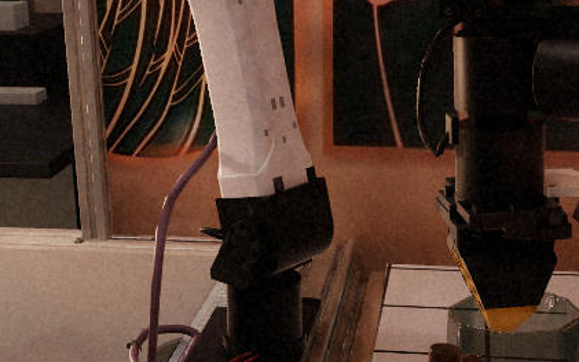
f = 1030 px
Work out which of the spot at <103, 35> and the spot at <274, 142> is closer to the camera. -> the spot at <274, 142>
How far are the spot at <103, 35> and the spot at <157, 17> from each other (cm)? A rough figure will do. -> 7 cm
Is the spot at <484, 161> further back in the scene than the spot at <366, 83>? -> no
Tell me how far into the scene the spot at <157, 17> sits, measured from the camera. Use cm. A rough figure will do. -> 113 cm
Quick one: depth of the spot at <363, 174> (cm)? A rough figure will do. -> 115 cm
At what distance from the camera does the spot at <169, 75> appear (cm)? A rough figure will do. -> 115 cm
